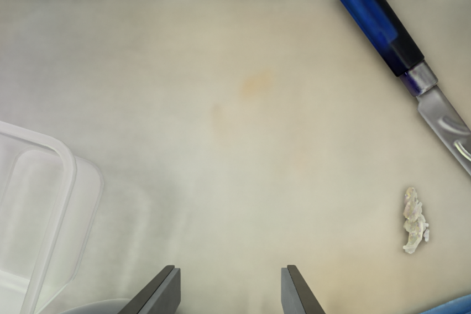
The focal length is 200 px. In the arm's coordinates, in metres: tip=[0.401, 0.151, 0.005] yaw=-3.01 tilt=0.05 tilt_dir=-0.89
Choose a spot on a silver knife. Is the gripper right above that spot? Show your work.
Silver knife: at (420, 84)
Where the gripper would land: (241, 236)
Error right in the picture: about 0.154 m
Error up in the picture: about 0.135 m
Picture right, in the arm's axes = (cos(yaw), sin(yaw)) = (cos(-3.01), sin(-3.01)) = (-0.991, -0.131)
Picture up, in the arm's axes = (-sin(yaw), cos(yaw)) = (0.131, -0.991)
Move = error right * picture right + error up * picture up = 0.154 * (-0.991, -0.131) + 0.135 * (0.131, -0.991) = (-0.135, -0.154) m
New position = tip + move = (0.401, 0.151) + (-0.135, -0.154) = (0.266, -0.003) m
Distance to move = sqrt((-0.135)^2 + (-0.154)^2) = 0.205 m
Lined up (within 0.02 m)? 0.205 >= 0.02, so no
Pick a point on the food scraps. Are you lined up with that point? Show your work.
Food scraps: at (414, 228)
Where the gripper would land: (241, 236)
Error right in the picture: about 0.153 m
Error up in the picture: about 0.011 m
Picture right, in the arm's axes = (cos(yaw), sin(yaw)) = (cos(-3.01), sin(-3.01)) = (-0.991, -0.131)
Picture up, in the arm's axes = (-sin(yaw), cos(yaw)) = (0.131, -0.991)
Move = error right * picture right + error up * picture up = 0.153 * (-0.991, -0.131) + 0.011 * (0.131, -0.991) = (-0.150, -0.031) m
New position = tip + move = (0.401, 0.151) + (-0.150, -0.031) = (0.251, 0.120) m
Distance to move = sqrt((-0.150)^2 + (-0.031)^2) = 0.153 m
Lined up (within 0.02 m)? 0.153 >= 0.02, so no
